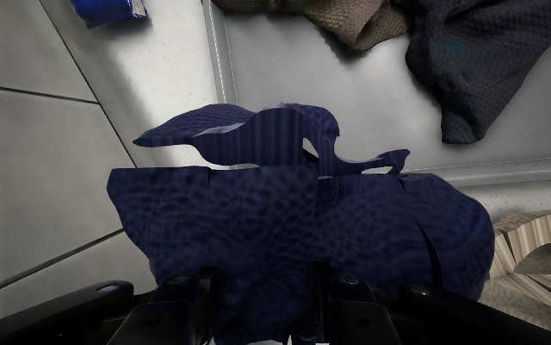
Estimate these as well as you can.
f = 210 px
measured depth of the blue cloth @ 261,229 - 9 cm
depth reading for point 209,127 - 13 cm
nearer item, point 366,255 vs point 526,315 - point 366,255
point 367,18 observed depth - 21 cm
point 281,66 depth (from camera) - 27 cm
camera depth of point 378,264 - 9 cm
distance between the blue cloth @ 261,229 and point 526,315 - 28 cm
